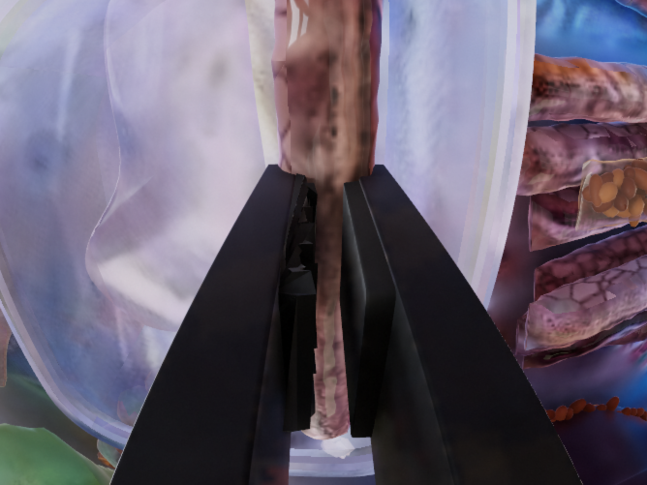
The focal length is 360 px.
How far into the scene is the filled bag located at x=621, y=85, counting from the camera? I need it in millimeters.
Depth: 79 mm.
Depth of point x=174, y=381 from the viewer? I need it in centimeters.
Maybe 2.4 cm.
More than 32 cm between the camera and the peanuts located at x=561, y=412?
No.
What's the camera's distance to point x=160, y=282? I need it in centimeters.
Looks like 11.6 cm.
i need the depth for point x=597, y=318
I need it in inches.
Its depth is about 3.8 in.
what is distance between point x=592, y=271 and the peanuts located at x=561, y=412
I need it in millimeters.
About 115 mm.
